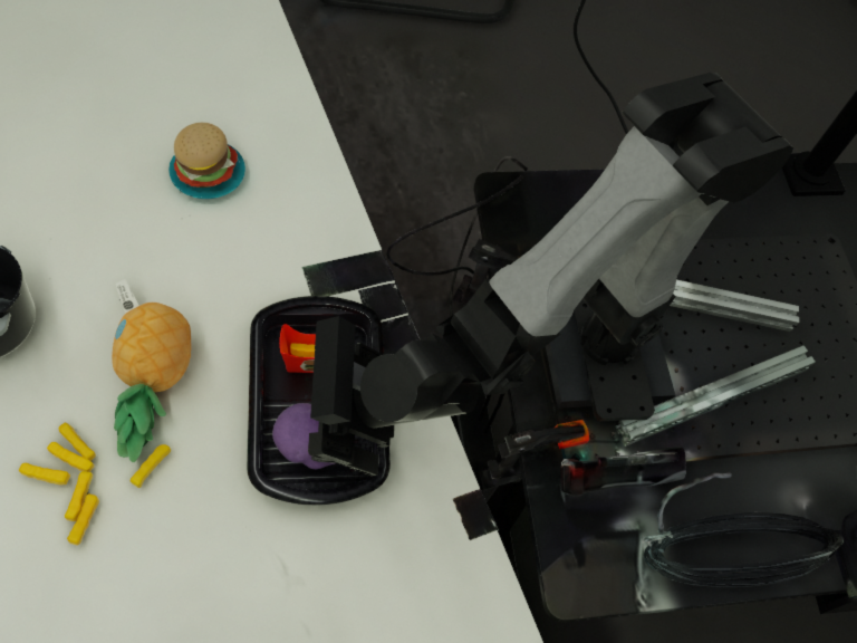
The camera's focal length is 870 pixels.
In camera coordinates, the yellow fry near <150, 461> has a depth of 37 inches.
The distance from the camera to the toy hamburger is 43 inches.
